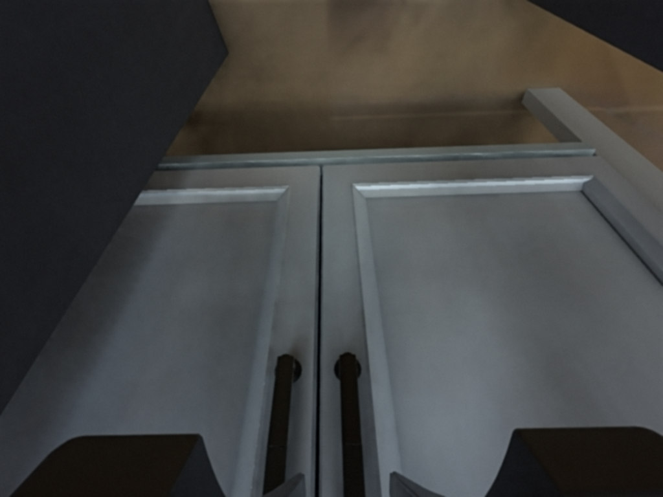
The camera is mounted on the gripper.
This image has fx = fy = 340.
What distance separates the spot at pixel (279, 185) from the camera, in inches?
14
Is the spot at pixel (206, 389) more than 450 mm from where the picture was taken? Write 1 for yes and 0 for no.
0
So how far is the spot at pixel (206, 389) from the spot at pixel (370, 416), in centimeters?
11
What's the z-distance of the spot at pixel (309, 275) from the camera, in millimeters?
273
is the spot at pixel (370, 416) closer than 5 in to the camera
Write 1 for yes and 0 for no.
0
